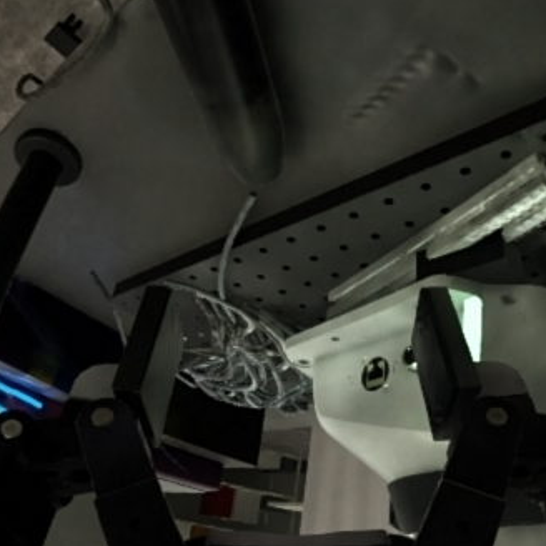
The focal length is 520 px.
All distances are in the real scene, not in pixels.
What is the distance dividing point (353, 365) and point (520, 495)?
14.7 centimetres

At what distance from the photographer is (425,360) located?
128mm

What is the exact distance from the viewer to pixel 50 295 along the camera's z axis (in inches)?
20.38

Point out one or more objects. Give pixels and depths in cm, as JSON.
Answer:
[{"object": "tapered cylinder", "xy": [198, 20], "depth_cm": 18.9}]

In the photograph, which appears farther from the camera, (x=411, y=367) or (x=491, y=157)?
(x=411, y=367)

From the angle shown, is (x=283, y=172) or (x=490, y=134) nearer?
(x=490, y=134)

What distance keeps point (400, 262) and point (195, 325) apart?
223 millimetres

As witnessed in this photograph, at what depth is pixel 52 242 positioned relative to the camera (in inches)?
16.93

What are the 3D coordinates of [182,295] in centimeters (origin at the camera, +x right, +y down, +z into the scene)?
(-7.7, 2.0, 43.8)

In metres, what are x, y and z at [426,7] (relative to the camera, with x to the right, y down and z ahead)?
(0.070, -0.120, 0.207)

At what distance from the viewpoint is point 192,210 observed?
1.188ft

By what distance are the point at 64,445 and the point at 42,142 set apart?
0.262 meters

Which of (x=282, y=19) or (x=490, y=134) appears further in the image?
(x=490, y=134)

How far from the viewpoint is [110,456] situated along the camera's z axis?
9.4 cm

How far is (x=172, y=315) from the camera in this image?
0.442 feet

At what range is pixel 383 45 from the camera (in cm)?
22.9

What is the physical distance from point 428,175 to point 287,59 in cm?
10.2

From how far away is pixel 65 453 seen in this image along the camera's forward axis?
97 mm
